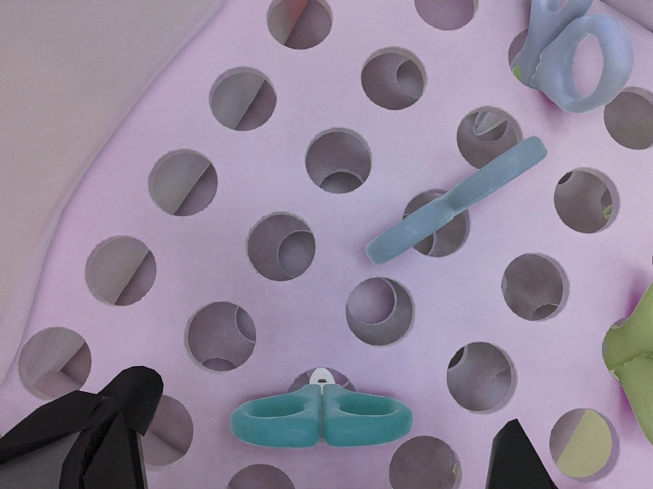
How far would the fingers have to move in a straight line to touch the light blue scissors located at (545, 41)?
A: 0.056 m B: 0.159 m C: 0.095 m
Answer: B
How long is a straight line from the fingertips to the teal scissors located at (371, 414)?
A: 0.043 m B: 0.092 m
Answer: A
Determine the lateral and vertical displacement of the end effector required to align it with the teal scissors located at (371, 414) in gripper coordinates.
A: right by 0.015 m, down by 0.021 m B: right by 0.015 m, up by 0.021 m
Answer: A
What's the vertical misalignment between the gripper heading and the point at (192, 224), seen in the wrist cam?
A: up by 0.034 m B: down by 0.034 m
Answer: A
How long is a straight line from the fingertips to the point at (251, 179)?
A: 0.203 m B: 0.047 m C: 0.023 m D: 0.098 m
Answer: D
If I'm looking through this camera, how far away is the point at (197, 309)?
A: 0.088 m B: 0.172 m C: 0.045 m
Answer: B
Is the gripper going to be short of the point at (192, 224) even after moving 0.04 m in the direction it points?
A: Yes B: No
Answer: A
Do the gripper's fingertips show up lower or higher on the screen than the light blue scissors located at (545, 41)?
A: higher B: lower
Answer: B
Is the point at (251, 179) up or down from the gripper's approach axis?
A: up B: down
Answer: A
